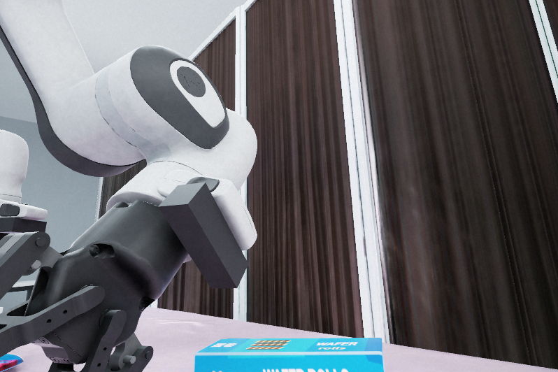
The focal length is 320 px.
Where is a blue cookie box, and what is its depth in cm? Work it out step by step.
Position in the image: (338, 365)
Endpoints: (193, 369), (385, 369)
Apparent size = 385 − 193 = 192 px
Physical size ≈ 20.6 cm
Depth = focal length × physical size ÷ apparent size = 320 × 20.6 ÷ 192 = 34.3 cm
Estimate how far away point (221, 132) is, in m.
0.328
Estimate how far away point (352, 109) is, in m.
0.686
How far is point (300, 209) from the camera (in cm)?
78.2
